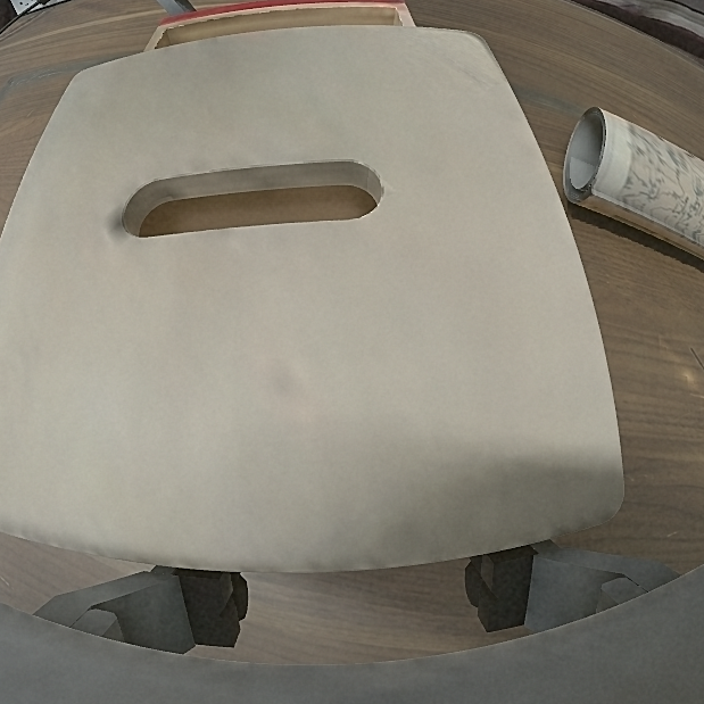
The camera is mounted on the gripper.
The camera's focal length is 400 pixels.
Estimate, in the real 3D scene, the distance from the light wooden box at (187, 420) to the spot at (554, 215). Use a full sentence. The estimated distance from the spot at (554, 215) to the light wooden box at (187, 420) is 8.9 cm.
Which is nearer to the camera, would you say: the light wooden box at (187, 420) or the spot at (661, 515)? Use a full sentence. Of the light wooden box at (187, 420) and the spot at (661, 515), the shallower in depth is the light wooden box at (187, 420).
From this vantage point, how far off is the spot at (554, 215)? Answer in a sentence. The distance from the camera to the spot at (554, 215) comes out to 8.1 cm.
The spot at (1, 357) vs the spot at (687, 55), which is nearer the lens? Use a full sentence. Out of the spot at (1, 357) and the spot at (687, 55), closest to the camera is the spot at (1, 357).
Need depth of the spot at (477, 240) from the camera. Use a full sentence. Looking through the camera, the spot at (477, 240) is about 7.8 cm away.
